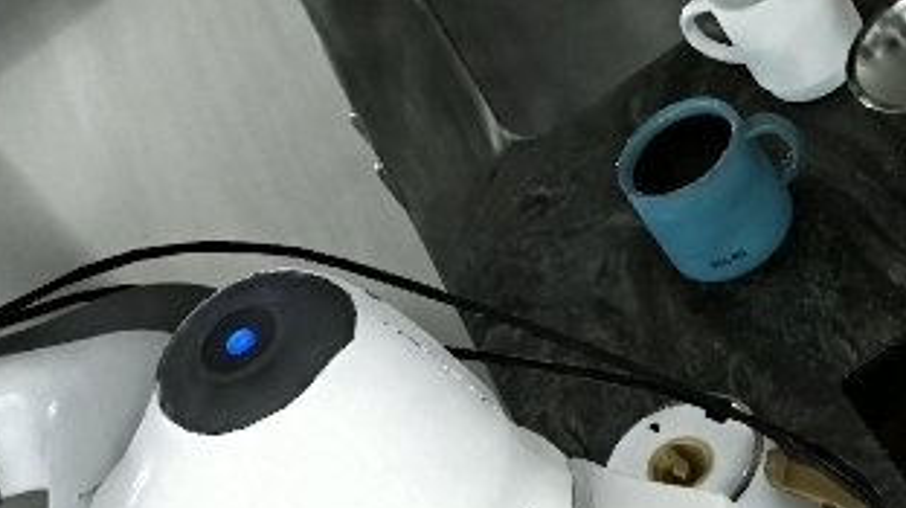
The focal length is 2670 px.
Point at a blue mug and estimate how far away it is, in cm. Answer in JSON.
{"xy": [709, 161], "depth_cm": 166.0}
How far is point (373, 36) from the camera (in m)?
1.999
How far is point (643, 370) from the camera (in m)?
1.047
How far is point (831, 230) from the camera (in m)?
1.628
